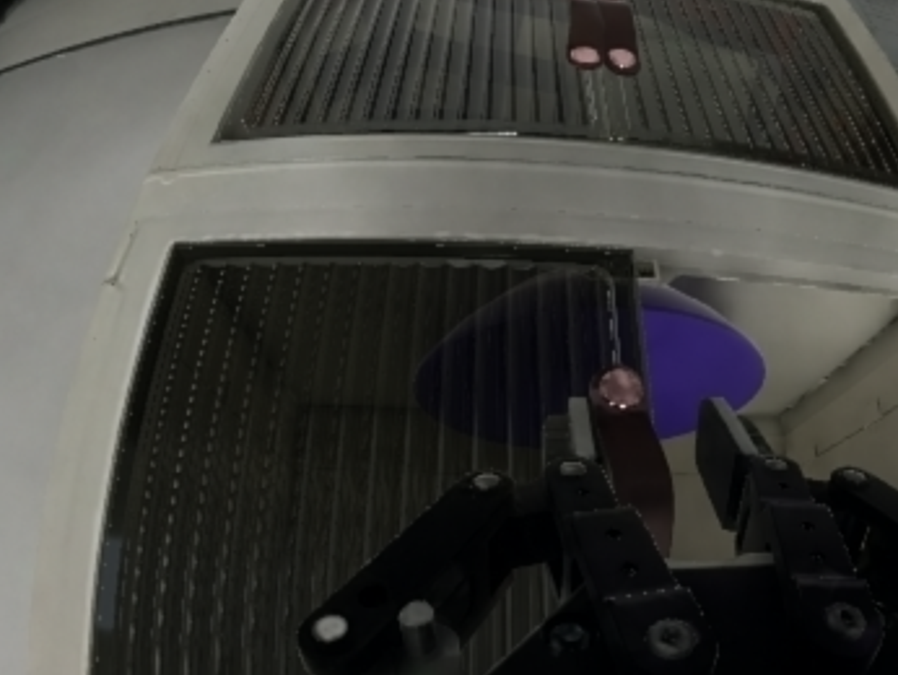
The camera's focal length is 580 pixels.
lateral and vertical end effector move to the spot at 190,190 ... Left: 7.4 in; up: 2.9 in.
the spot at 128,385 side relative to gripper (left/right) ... Left.
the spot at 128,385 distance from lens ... 7.3 in.
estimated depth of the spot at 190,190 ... 8.9 in.
